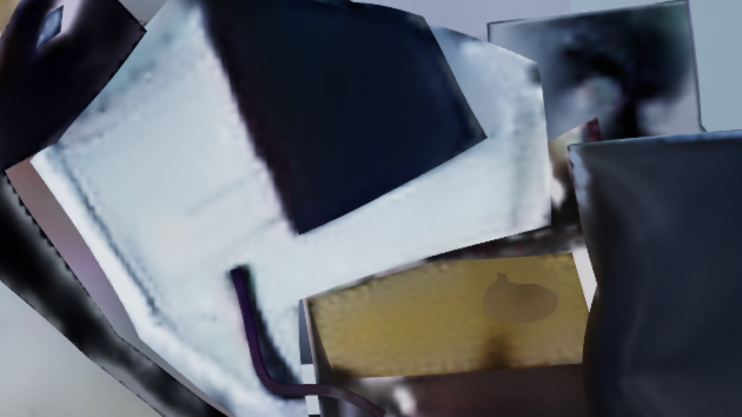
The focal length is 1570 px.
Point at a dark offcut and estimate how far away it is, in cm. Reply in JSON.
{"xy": [401, 131], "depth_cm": 66.1}
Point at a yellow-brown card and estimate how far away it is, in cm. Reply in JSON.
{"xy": [455, 330], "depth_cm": 67.5}
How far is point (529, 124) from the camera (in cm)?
66.1
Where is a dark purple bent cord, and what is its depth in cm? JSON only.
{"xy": [247, 311], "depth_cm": 66.8}
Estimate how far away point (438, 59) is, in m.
0.66
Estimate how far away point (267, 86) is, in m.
0.67
